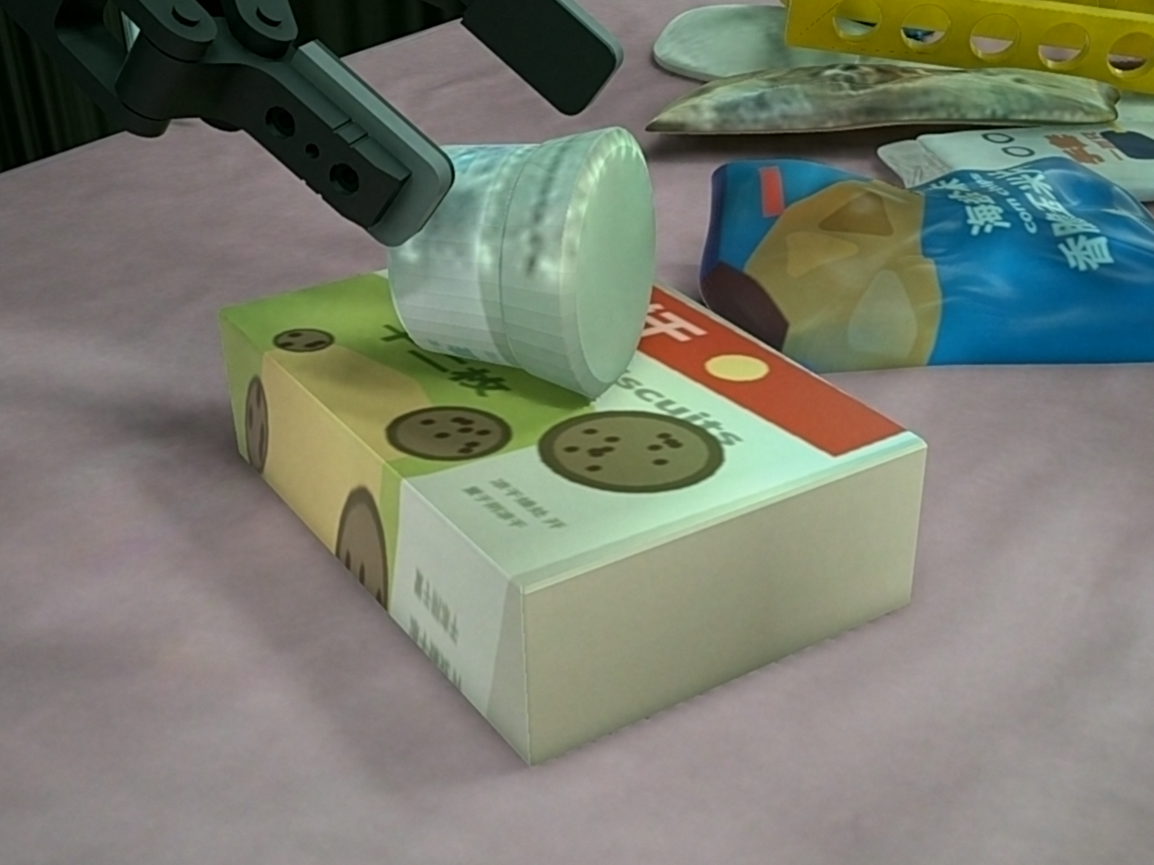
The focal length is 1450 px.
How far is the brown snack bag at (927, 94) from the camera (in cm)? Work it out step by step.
Physical span ≈ 19.6 cm
Endpoints: (673, 101), (1118, 90)
Apparent span = √((1118 − 673)² + (101 − 90)²) = 445 px
Distance from the camera = focal length × physical span / apparent span = 1450 × 19.6 / 445 = 63.9 cm
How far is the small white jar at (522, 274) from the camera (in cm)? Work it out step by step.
Physical span ≈ 5.0 cm
Endpoints: (515, 144), (529, 372)
Apparent span = √((529 − 515)² + (372 − 144)²) = 228 px
Distance from the camera = focal length × physical span / apparent span = 1450 × 5.0 / 228 = 31.8 cm
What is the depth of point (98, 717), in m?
0.296
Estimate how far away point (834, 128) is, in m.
0.598
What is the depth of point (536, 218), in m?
0.300
